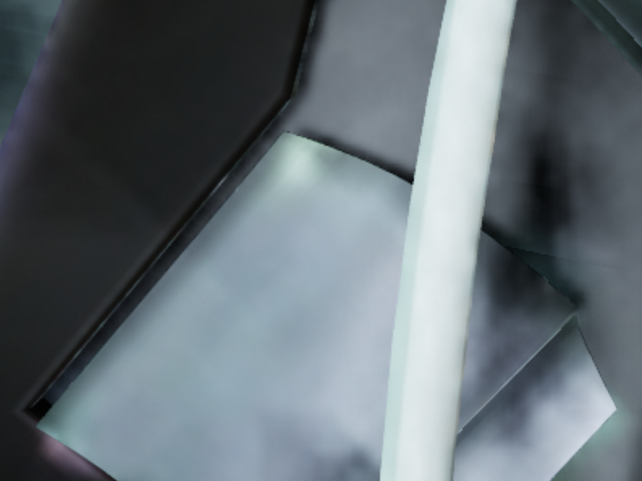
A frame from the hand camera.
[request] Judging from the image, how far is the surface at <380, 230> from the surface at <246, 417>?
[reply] 22 mm
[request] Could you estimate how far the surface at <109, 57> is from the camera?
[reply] 113 mm
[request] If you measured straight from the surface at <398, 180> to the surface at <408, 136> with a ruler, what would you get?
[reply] 7 mm
